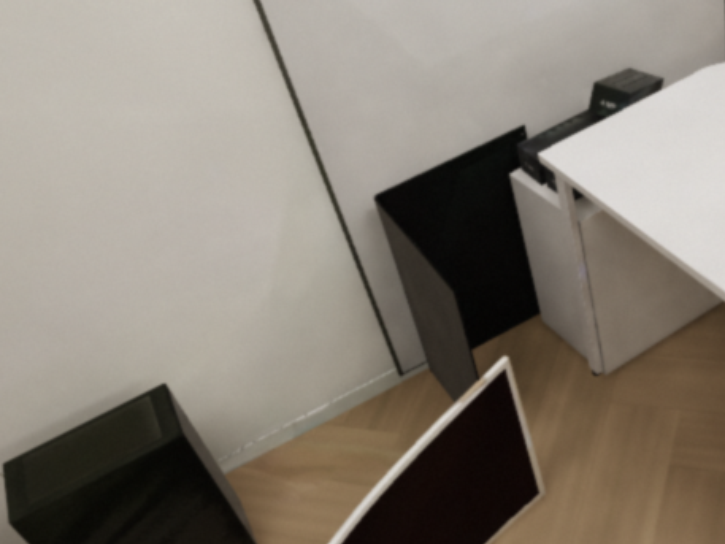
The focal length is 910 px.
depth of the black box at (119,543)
approx. 2.12 m

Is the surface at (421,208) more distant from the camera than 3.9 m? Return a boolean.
false

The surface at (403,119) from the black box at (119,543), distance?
approx. 1.21 m

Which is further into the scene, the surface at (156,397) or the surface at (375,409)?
the surface at (375,409)

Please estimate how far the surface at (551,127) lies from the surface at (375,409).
approx. 0.93 m

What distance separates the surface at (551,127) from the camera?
approx. 2.34 m

